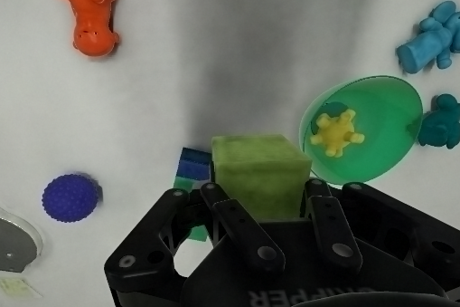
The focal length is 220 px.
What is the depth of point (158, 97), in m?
0.35
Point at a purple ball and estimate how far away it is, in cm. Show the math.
Pixel: (67, 200)
Opposite edges: (70, 175), (70, 222)
Size in pixels = 222 - 175 = 47 px
Actual size ≈ 8.1 cm
Distance = focal length · actual size / size in pixels = 220 · 8.1 / 47 = 37.9 cm
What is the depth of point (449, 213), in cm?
45.0
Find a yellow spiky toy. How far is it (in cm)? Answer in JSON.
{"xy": [341, 137], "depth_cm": 31.6}
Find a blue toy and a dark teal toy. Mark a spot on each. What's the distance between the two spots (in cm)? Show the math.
Blue toy: pixel (453, 39), depth ≈ 28.7 cm
Dark teal toy: pixel (442, 125), depth ≈ 31.5 cm
Difference in the image plane ≈ 10.8 cm
Depth difference = 31.5 - 28.7 = 2.8 cm
Straight-line distance = √(difference in the image plane² + depth difference²) = √(10.8² + 2.8²) = 11.2 cm
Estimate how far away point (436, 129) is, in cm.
32.4
